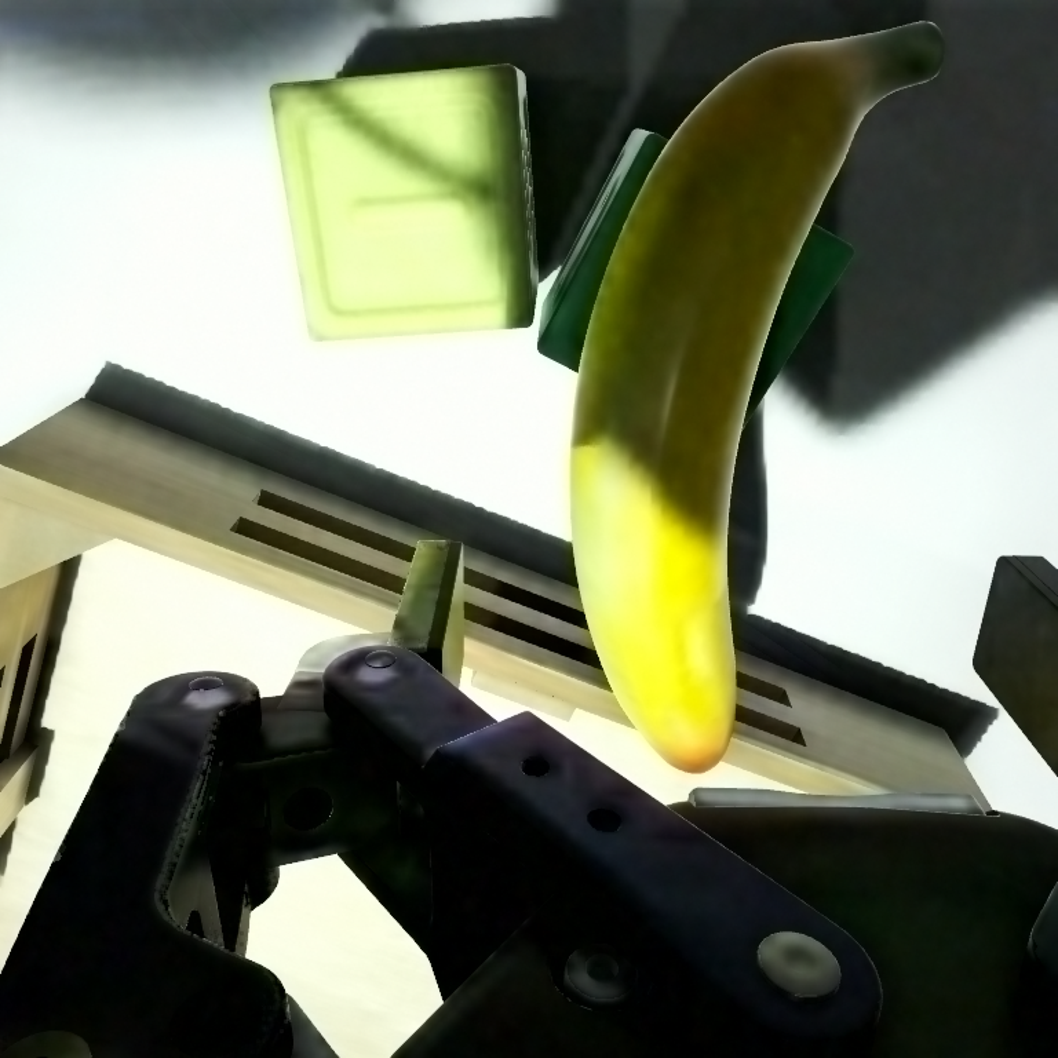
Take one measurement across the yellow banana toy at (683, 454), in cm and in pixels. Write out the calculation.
Actual span ≈ 14.1 cm
Edge pixels: (610, 687), (813, 41)
Span in the image = √((813 - 610)² + (687 - 41)²) = 677 px
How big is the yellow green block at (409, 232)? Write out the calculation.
Actual span ≈ 5.5 cm
Edge pixels: (396, 73), (418, 336)
Span in the image = √((418 - 396)² + (336 - 73)²) = 264 px
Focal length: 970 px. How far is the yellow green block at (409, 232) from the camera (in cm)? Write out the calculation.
Distance from the camera = focal length × actual span / span in the image = 970 × 5.5 / 264 = 20.2 cm
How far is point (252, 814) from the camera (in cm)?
10.6
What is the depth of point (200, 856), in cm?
8.9
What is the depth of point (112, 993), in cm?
6.9
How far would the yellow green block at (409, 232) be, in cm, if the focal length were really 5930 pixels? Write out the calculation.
Distance from the camera = focal length × actual span / span in the image = 5930 × 5.5 / 264 = 123.5 cm
